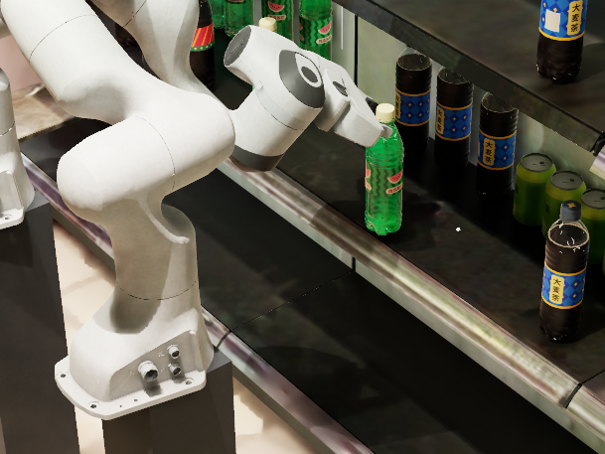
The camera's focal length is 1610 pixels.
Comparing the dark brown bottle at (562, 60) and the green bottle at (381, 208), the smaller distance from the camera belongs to the dark brown bottle.
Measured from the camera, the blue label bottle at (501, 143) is 268 centimetres away.
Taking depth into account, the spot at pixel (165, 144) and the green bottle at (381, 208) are 68 centimetres apart.
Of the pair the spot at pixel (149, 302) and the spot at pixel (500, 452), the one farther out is the spot at pixel (500, 452).
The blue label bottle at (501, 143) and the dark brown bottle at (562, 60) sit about 50 centimetres from each other.
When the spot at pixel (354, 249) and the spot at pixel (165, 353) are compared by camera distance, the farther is the spot at pixel (354, 249).
